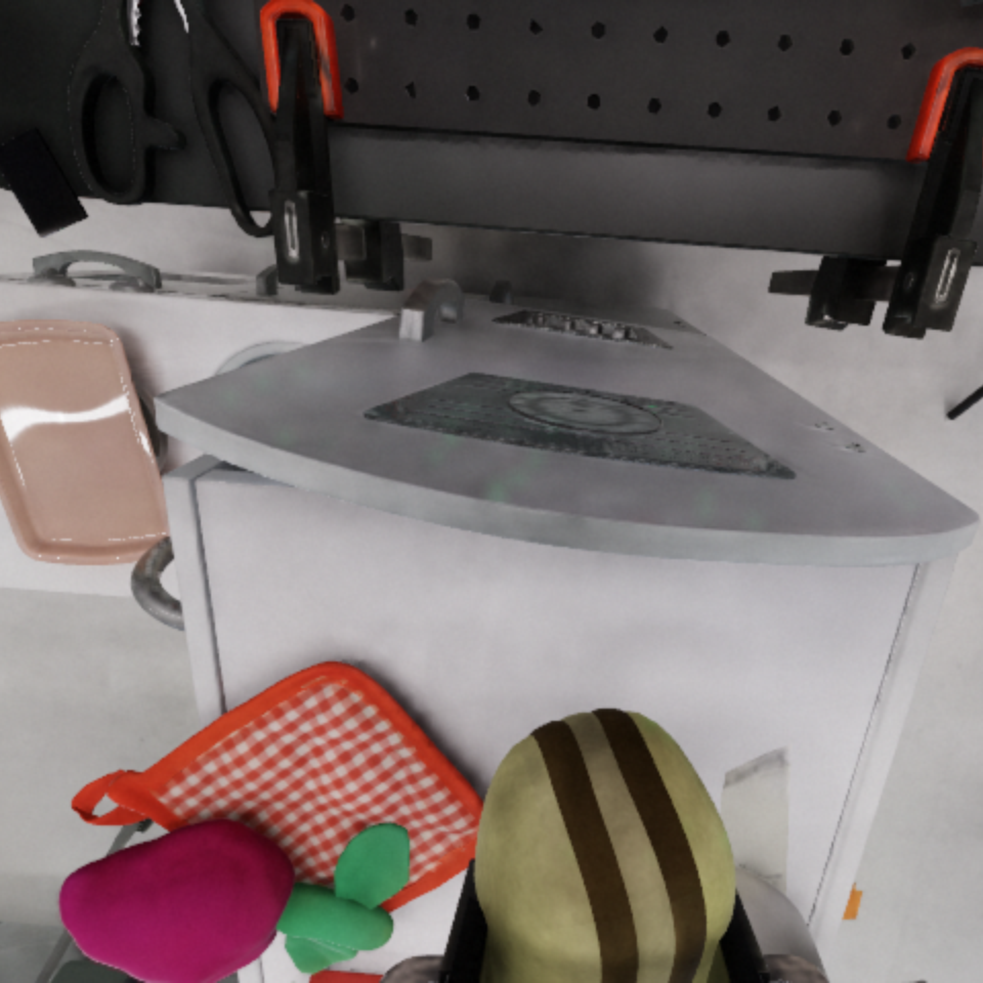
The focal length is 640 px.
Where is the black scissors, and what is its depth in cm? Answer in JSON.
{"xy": [82, 93], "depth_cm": 27.0}
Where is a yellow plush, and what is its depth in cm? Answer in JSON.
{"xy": [599, 891], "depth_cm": 10.9}
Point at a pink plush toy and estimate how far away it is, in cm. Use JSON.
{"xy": [195, 873], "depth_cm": 22.0}
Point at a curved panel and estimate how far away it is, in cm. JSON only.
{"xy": [412, 408], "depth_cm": 21.0}
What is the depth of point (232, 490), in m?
0.207
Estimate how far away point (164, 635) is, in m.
1.191
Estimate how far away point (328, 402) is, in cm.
20.9
